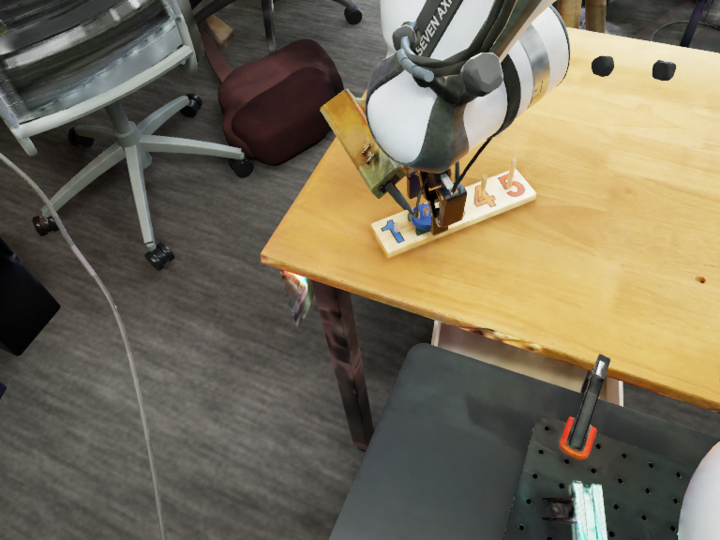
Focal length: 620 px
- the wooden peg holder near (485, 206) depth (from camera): 812 millimeters
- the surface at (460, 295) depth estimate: 751 millimeters
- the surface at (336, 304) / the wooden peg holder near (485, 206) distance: 260 millimeters
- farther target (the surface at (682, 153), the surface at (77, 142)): The surface at (77, 142)
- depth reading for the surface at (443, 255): 787 millimeters
